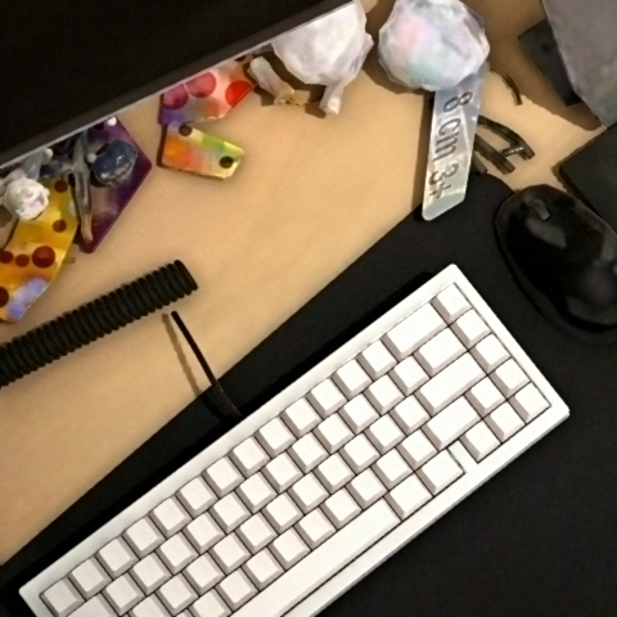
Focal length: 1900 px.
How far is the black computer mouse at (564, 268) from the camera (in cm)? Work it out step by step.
Real size ≈ 6.6 cm
Opposite edges: (530, 296), (613, 230)
Size in pixels = √((613 - 530)² + (296 - 230)²) = 106 px
Distance from the camera = focal length × real size / size in pixels = 1900 × 6.6 / 106 = 118.3 cm
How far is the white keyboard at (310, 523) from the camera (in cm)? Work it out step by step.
Real size ≈ 11.7 cm
Opposite edges: (237, 425), (356, 583)
Size in pixels = √((356 - 237)² + (583 - 425)²) = 198 px
Distance from the camera = focal length × real size / size in pixels = 1900 × 11.7 / 198 = 112.3 cm
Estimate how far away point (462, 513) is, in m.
1.151
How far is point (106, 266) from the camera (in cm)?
119.5
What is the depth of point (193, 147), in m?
1.212
